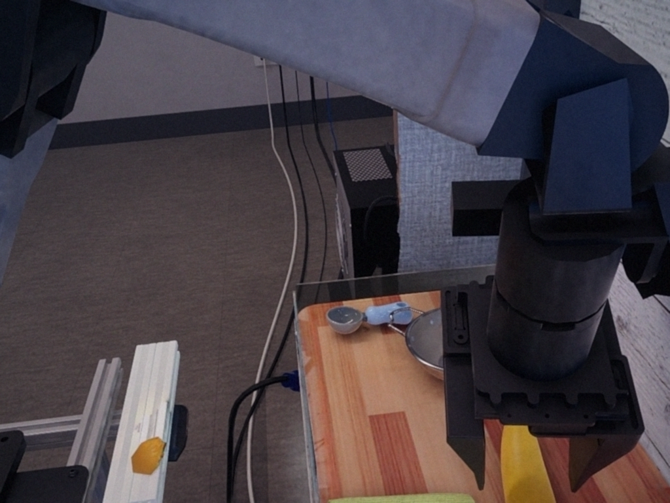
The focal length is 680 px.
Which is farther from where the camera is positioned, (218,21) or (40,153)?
(40,153)

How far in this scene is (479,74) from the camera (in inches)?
10.29

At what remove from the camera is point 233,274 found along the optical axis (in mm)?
1806

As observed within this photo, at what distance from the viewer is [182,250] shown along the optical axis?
194.1 cm

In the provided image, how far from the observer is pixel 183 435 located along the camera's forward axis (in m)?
0.588

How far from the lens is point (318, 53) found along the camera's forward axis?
0.887 ft

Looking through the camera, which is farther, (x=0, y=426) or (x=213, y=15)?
(x=0, y=426)

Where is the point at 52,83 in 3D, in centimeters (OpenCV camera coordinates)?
(-12.5, -7.4, 30.3)

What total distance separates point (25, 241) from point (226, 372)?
0.972 metres

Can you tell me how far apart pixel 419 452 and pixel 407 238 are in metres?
0.261

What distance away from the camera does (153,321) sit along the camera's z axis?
1637mm

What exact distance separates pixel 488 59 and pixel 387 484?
335 mm

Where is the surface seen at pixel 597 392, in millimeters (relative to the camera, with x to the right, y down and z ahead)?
(141, 76, 367)

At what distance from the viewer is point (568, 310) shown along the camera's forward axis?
32.3 centimetres

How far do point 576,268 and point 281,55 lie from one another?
15.5 centimetres

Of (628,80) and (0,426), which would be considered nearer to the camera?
(628,80)

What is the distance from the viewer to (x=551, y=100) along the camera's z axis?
266 millimetres
